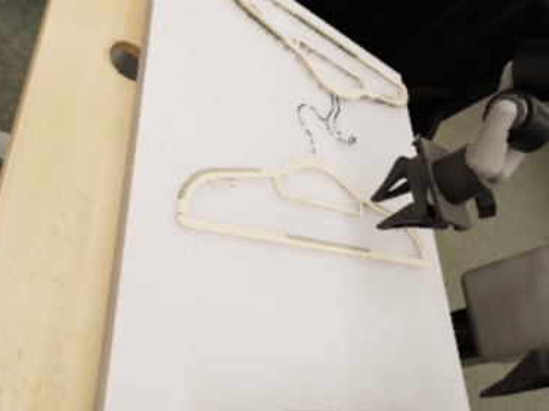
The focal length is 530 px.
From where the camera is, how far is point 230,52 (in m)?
0.647

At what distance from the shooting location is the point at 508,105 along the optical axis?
499 mm

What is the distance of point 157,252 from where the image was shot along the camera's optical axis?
475mm

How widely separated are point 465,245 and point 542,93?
6.366 ft

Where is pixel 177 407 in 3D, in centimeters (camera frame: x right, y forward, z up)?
(-7.4, 43.8, -15.6)

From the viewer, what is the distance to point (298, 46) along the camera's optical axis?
740mm

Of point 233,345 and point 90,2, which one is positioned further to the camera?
point 90,2

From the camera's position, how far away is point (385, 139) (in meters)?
0.835

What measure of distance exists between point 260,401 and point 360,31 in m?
1.726

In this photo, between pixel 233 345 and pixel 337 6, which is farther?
pixel 337 6

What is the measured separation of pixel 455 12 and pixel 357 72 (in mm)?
1280

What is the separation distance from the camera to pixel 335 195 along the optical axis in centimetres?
68.5

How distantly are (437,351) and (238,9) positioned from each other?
0.528 meters

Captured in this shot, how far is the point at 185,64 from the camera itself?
58.4cm

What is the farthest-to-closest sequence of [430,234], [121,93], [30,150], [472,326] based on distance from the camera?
[472,326]
[430,234]
[121,93]
[30,150]

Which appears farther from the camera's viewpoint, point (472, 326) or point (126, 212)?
point (472, 326)

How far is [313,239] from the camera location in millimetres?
615

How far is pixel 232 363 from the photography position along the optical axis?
0.487 metres

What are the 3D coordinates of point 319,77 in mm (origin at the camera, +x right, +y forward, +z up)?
(65, 745, 185)

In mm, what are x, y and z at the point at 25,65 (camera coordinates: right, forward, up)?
(-550, 1191, 314)

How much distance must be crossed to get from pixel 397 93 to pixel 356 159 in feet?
0.820

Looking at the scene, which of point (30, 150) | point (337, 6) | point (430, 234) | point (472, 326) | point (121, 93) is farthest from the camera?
point (337, 6)

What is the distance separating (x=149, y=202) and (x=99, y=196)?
4.3 cm
